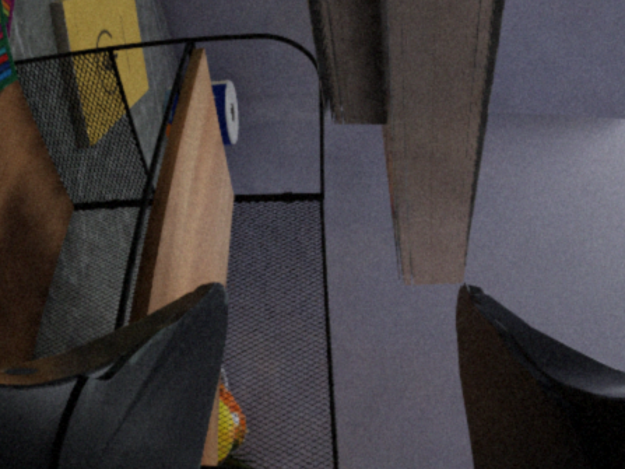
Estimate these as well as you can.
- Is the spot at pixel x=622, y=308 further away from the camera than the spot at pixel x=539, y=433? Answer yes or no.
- yes
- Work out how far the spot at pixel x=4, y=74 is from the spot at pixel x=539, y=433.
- approx. 35.4 cm
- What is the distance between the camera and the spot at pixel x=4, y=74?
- approx. 30.5 cm
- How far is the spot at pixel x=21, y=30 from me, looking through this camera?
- approx. 39.8 cm
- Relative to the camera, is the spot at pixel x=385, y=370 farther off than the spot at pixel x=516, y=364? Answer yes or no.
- yes
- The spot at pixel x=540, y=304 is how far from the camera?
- approx. 73.4 cm
